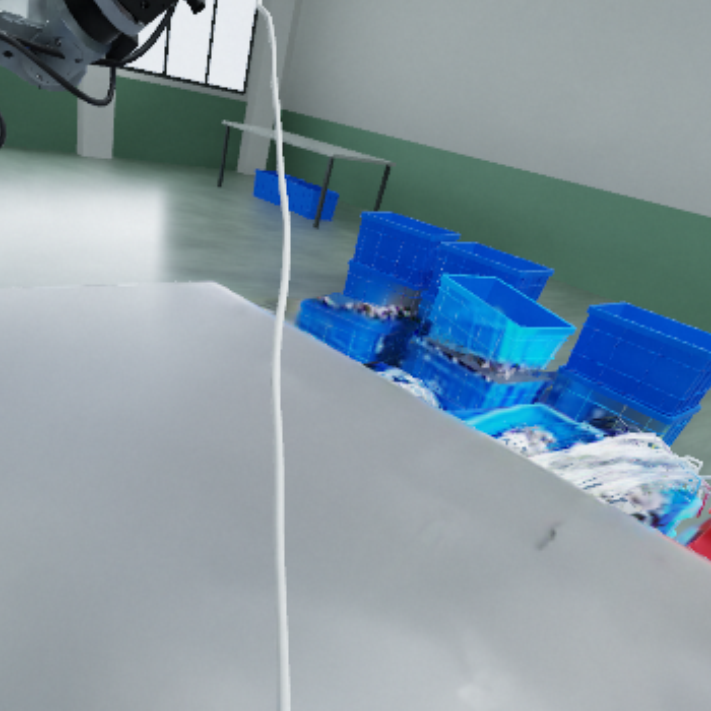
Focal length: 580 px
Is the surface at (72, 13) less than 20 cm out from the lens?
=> no
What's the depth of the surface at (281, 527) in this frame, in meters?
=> ~0.139 m
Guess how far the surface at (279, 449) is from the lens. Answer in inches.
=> ~5.9 in
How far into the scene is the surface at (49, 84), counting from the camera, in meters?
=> ~0.455 m
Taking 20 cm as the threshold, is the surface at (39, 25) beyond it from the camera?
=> yes
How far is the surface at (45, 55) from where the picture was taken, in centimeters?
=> ~43.3 cm
